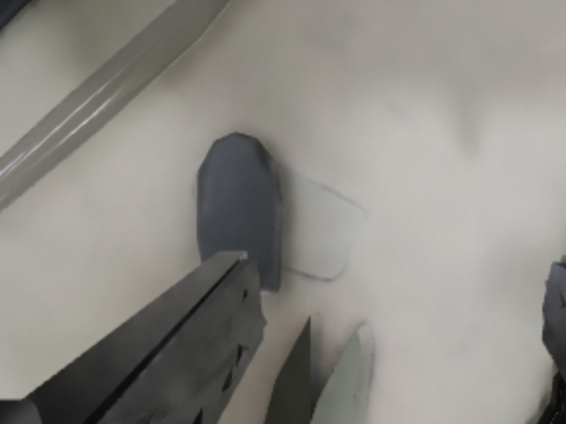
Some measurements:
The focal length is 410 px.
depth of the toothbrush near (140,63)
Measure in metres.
0.136
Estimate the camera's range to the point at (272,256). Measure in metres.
0.130
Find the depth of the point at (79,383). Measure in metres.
0.043
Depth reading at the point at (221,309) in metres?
0.057
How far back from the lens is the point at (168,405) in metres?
0.045
